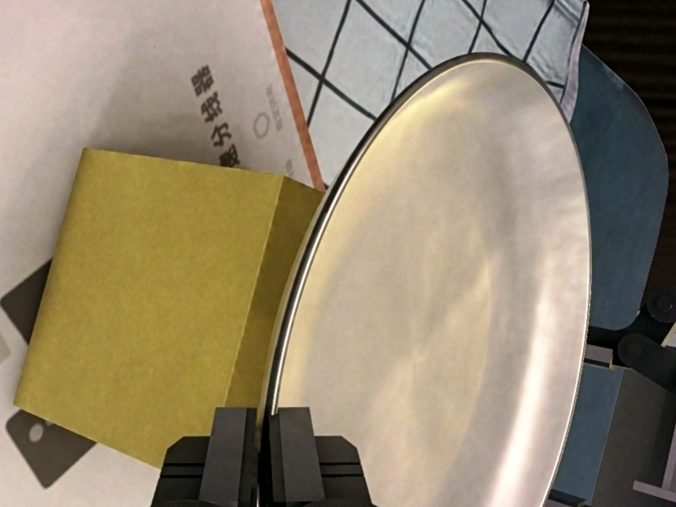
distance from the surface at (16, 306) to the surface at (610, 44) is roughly 31.0 inches
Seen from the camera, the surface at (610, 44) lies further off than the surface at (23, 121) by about 26.9 inches.
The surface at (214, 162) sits 11.1 inches from the camera.
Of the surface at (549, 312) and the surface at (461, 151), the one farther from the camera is the surface at (549, 312).
